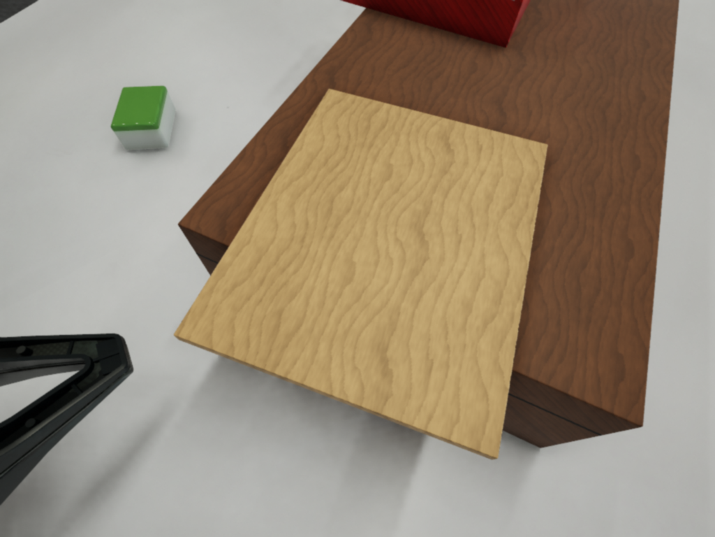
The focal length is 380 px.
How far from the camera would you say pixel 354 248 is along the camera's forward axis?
0.582 ft

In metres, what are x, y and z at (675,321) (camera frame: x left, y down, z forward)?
(-0.222, 0.037, 0.269)

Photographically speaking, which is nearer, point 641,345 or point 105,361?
point 105,361

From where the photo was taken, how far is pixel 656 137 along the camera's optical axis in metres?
0.229

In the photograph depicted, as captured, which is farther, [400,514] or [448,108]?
[448,108]

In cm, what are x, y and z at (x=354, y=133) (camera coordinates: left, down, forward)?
(0.2, -7.6, 21.5)

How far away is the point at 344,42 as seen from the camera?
269mm

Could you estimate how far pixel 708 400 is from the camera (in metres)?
0.242

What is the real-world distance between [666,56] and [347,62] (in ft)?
0.736

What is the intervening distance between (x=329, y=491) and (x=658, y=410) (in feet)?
0.680

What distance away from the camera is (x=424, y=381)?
0.486 feet

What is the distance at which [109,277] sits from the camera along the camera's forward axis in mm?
275

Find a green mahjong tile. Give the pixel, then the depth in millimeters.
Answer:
(135, 122), 316 millimeters

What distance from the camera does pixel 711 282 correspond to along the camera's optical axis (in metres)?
0.285

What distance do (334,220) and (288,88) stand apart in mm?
260

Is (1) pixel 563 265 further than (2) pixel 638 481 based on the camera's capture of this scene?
No

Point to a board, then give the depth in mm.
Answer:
(356, 286), 168 mm

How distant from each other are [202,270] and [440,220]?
18.0 cm

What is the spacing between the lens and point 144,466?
0.217 meters
